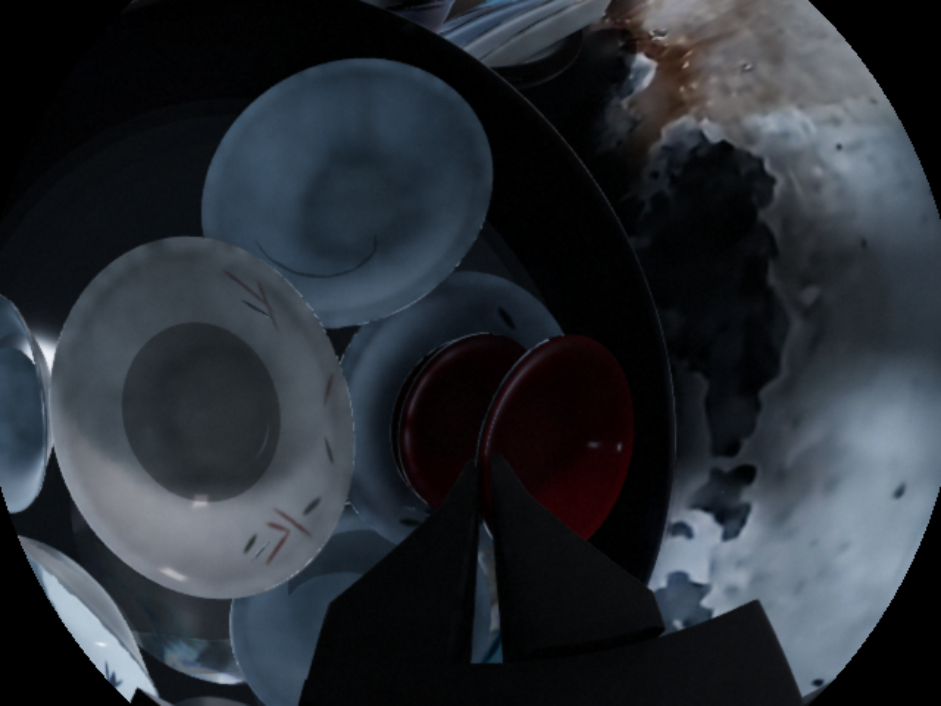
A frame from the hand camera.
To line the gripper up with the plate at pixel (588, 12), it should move 3.2 inches right and 10.2 inches up.
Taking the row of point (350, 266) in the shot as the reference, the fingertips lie below it.
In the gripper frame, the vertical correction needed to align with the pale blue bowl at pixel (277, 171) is 4.5 inches up.
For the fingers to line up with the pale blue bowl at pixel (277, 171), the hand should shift 4.5 inches left.
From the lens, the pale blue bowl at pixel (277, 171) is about 5.8 inches away.
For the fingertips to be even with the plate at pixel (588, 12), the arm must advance 6.2 inches.
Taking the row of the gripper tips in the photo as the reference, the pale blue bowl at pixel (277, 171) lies above it.
